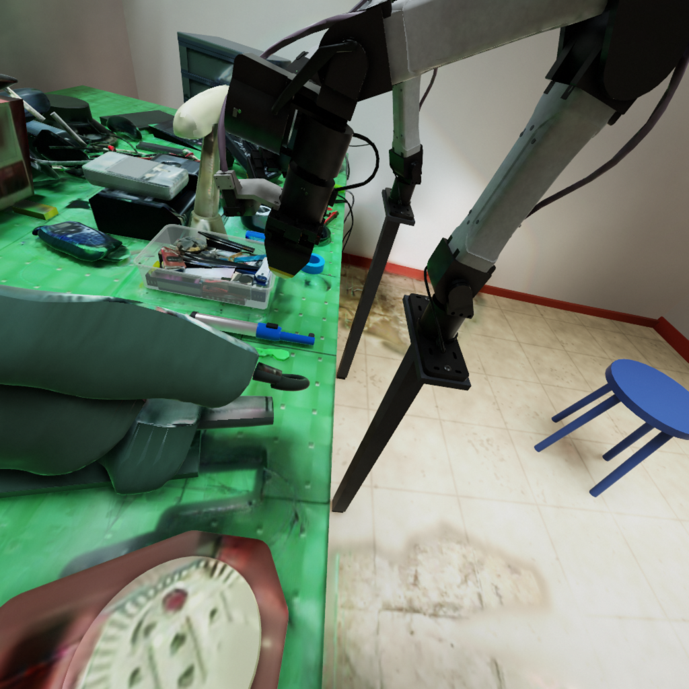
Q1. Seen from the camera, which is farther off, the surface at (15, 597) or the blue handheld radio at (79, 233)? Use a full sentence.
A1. Of the two, the surface at (15, 597) and the blue handheld radio at (79, 233), the farther is the blue handheld radio at (79, 233).

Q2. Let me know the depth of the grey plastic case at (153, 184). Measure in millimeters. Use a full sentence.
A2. The picture puts the grey plastic case at (153, 184) at a depth of 548 mm.

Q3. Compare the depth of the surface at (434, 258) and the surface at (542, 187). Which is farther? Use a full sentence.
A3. Seen from the camera, of the surface at (434, 258) and the surface at (542, 187) the further one is the surface at (434, 258).

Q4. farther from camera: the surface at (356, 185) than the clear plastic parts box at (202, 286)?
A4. no

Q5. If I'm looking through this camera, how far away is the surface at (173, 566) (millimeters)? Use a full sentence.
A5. Seen from the camera, the surface at (173, 566) lies at a depth of 242 mm.

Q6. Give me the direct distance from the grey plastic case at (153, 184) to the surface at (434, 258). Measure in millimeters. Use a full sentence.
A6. The distance of the grey plastic case at (153, 184) from the surface at (434, 258) is about 480 mm.

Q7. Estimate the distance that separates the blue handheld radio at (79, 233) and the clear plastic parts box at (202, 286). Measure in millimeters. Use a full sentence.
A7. The direct distance between the blue handheld radio at (79, 233) and the clear plastic parts box at (202, 286) works out to 224 mm.

